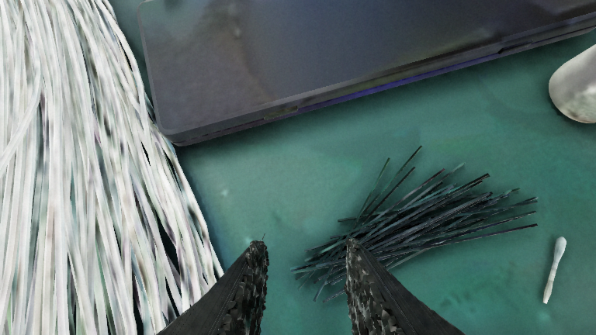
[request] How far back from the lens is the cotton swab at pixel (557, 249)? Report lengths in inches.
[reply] 6.2
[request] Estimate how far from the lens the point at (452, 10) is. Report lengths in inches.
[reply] 6.9
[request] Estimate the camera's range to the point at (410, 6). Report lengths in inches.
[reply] 7.0
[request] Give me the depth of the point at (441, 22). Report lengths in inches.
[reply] 6.8
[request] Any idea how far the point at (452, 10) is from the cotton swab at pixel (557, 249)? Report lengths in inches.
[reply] 6.3
